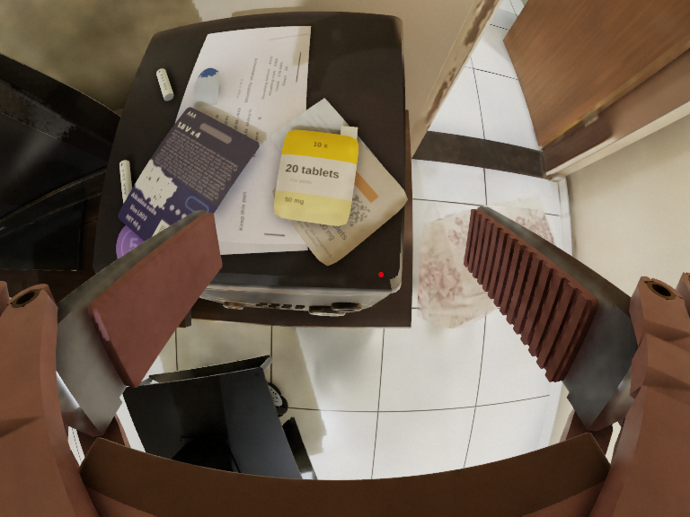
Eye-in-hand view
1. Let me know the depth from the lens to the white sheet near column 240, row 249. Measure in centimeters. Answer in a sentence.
The white sheet near column 240, row 249 is at a depth of 22.1cm.
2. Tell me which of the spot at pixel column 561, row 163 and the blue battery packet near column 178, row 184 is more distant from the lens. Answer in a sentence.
Of the spot at pixel column 561, row 163 and the blue battery packet near column 178, row 184, the one sitting further away is the spot at pixel column 561, row 163.
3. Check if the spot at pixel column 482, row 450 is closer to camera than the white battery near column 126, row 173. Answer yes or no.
No
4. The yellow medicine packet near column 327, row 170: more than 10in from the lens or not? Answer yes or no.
No
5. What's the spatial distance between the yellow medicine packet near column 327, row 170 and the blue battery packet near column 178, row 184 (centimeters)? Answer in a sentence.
The distance from the yellow medicine packet near column 327, row 170 to the blue battery packet near column 178, row 184 is 12.0cm.
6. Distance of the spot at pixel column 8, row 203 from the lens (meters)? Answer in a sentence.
Measured from the camera, the spot at pixel column 8, row 203 is 0.302m away.
